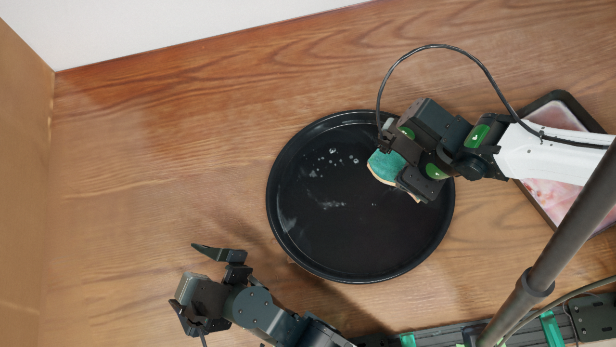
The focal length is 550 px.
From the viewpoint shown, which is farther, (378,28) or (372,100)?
(378,28)

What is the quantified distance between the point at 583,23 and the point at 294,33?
62.1cm

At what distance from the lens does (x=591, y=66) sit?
3.652 feet

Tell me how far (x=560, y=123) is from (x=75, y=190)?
39.51 inches

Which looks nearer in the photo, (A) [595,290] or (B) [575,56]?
(A) [595,290]

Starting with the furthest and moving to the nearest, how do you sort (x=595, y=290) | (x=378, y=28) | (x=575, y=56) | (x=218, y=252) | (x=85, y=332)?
(x=378, y=28) → (x=575, y=56) → (x=85, y=332) → (x=595, y=290) → (x=218, y=252)

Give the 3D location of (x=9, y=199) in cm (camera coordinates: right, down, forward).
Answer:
(-57.5, 5.0, 106.3)

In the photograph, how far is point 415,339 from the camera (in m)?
0.933

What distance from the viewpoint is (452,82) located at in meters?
1.149

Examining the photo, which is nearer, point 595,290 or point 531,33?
point 595,290

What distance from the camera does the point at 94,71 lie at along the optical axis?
131.6 centimetres

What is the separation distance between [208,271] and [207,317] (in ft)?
0.953

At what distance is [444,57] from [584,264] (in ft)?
1.632

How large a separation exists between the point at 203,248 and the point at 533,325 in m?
0.554

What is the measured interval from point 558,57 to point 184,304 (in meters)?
0.888

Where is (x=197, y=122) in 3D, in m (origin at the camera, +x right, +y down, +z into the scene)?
(-0.243, -0.112, 1.209)

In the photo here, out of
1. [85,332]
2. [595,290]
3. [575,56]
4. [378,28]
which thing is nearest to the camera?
[595,290]

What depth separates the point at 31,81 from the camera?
1.221 metres

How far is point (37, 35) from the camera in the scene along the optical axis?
1.220 m

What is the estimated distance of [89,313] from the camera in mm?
1065

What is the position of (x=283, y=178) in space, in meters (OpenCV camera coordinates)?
(-0.050, 0.009, 1.114)

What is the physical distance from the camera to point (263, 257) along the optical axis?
1056 millimetres

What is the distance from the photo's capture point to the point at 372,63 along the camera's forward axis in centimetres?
120.0
